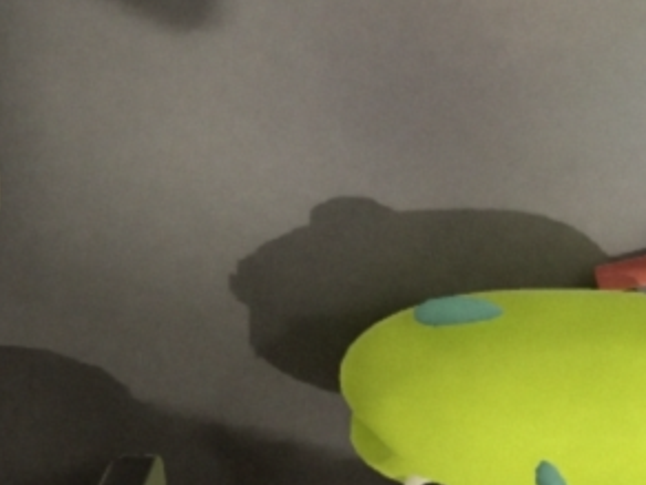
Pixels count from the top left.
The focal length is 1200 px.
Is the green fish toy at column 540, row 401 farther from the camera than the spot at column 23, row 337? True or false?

false

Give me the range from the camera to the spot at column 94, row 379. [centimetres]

27.5 centimetres

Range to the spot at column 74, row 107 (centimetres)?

23.5 centimetres

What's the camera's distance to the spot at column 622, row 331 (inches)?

8.7 inches

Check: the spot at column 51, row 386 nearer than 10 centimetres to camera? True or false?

false

